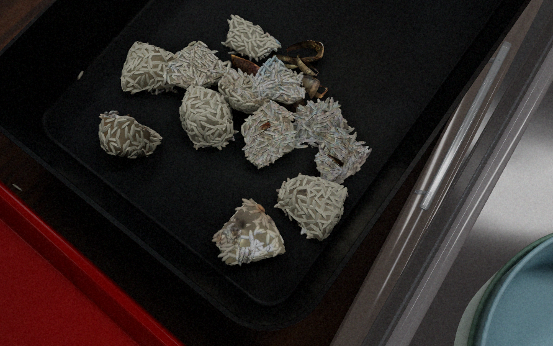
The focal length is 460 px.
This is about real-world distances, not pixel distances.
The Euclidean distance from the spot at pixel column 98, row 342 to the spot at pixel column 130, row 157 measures 0.090 m.
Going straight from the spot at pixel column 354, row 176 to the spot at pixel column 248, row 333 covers 0.095 m.
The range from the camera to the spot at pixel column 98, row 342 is 0.214 m.
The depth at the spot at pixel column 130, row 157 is 0.229 m.
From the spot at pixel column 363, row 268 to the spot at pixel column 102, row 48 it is 0.189 m.
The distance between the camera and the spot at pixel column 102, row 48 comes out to 0.258 m.
